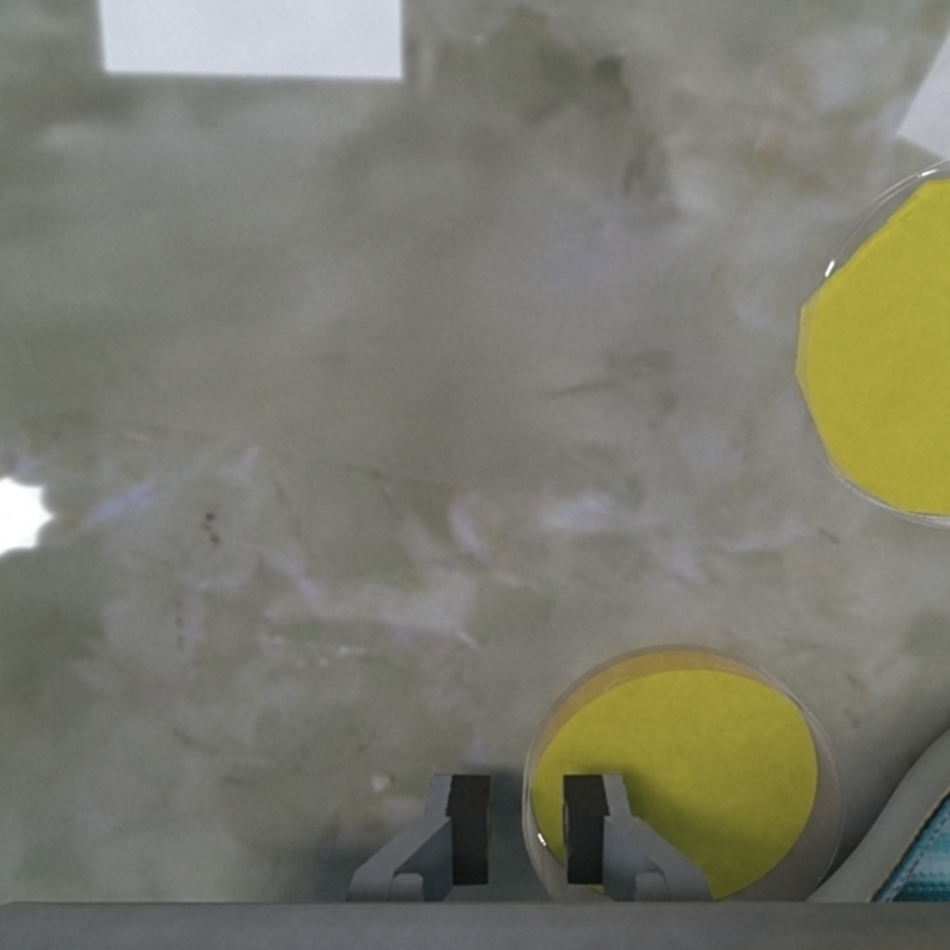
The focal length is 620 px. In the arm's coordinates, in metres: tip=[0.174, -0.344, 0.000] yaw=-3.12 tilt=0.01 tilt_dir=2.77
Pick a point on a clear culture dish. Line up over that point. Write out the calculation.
Clear culture dish: at (812, 856)
Where the gripper would land: (525, 762)
Error right in the image ≈ 0.078 m
Error up in the image ≈ -0.024 m
Image right, in the arm's axes = (cos(yaw), sin(yaw)) = (cos(-3.12), sin(-3.12)) = (-1.000, -0.022)
Image up, in the arm's axes = (-sin(yaw), cos(yaw)) = (0.022, -1.000)
Move = error right * image right + error up * image up = 0.078 * (-1.000, -0.022) + (-0.024) * (0.022, -1.000) = (-0.079, 0.022) m
New position = tip + move = (0.174, -0.344) + (-0.079, 0.022) = (0.095, -0.322) m
Length of the move = sqrt((-0.079)^2 + 0.022^2) = 0.082 m
Already lined up (within 0.02 m)? 0.082 >= 0.02, so no
